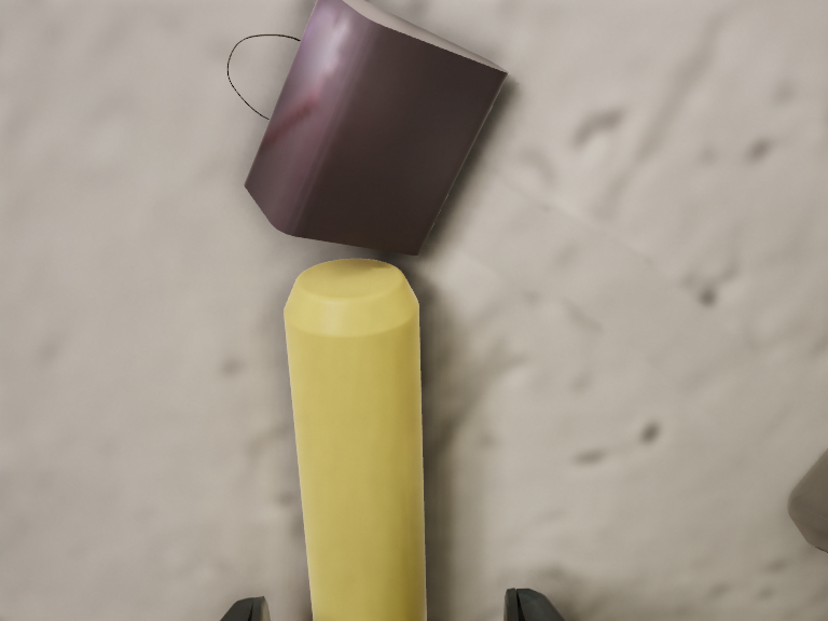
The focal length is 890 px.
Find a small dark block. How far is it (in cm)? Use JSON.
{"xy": [386, 155], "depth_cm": 7.7}
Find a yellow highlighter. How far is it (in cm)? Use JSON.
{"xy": [384, 575], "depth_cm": 9.0}
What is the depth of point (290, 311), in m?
0.082
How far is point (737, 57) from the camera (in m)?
0.083
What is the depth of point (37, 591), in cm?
10.6
